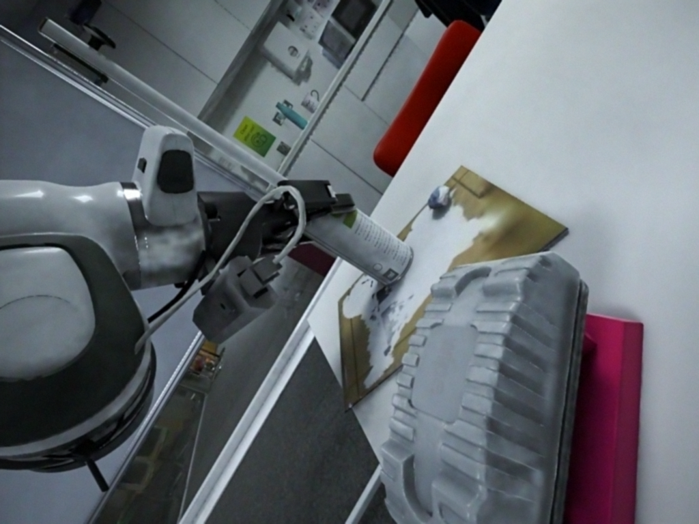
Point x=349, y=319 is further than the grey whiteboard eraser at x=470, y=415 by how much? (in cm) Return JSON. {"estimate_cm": 34.2}
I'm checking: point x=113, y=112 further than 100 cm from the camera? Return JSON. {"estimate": false}
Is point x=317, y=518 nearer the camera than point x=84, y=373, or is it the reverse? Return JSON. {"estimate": "point x=84, y=373"}
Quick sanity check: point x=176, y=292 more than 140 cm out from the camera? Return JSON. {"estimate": false}
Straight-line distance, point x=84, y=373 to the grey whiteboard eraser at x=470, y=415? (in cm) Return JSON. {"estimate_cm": 18.1}
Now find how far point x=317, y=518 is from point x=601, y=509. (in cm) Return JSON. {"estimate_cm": 163.4}
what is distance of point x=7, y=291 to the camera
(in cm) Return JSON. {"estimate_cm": 14.5}
